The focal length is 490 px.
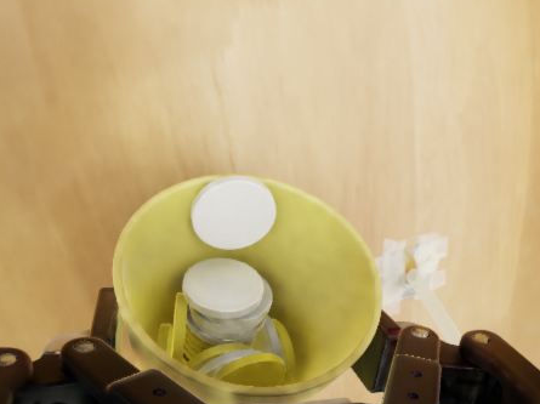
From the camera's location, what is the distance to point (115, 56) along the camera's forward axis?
174mm

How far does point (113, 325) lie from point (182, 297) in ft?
0.152

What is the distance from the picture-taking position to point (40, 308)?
0.206 metres

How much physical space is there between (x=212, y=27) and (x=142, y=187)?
72 millimetres

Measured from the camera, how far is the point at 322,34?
0.631 ft

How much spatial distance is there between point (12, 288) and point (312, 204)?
14.2 centimetres

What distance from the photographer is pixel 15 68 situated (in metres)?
0.164

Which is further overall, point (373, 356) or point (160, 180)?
point (160, 180)

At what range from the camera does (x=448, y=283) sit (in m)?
0.263

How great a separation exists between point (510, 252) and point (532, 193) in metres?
0.037

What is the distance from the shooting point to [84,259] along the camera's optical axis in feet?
0.665

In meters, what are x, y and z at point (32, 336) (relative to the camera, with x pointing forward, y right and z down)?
(0.211, -0.115, 0.066)

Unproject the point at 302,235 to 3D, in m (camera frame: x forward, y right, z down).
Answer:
(0.168, 0.011, 0.012)

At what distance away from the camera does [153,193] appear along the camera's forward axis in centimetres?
20.0

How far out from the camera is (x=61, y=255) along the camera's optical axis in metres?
0.199
